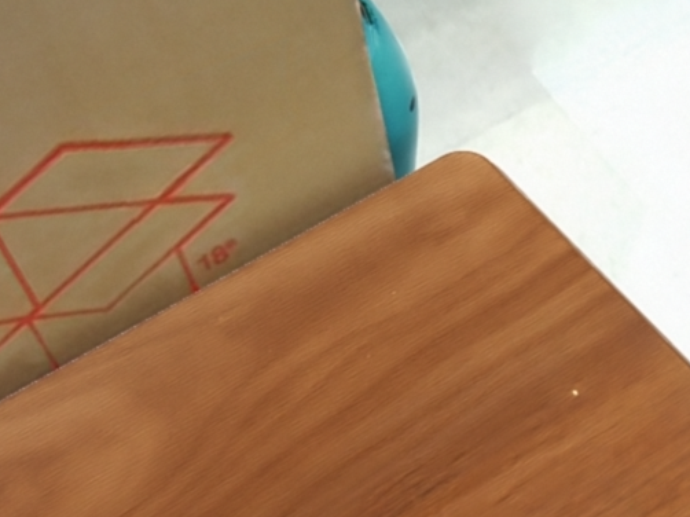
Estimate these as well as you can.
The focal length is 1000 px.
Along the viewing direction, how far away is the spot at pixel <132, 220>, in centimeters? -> about 31.3 centimeters
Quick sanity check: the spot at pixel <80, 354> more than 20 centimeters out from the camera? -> yes
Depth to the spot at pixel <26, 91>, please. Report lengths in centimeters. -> about 27.2 centimeters
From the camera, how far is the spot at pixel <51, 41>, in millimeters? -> about 268 millimeters
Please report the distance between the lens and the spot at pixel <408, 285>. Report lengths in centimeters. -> about 31.9 centimeters
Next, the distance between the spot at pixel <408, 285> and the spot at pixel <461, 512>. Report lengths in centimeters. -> about 7.6 centimeters
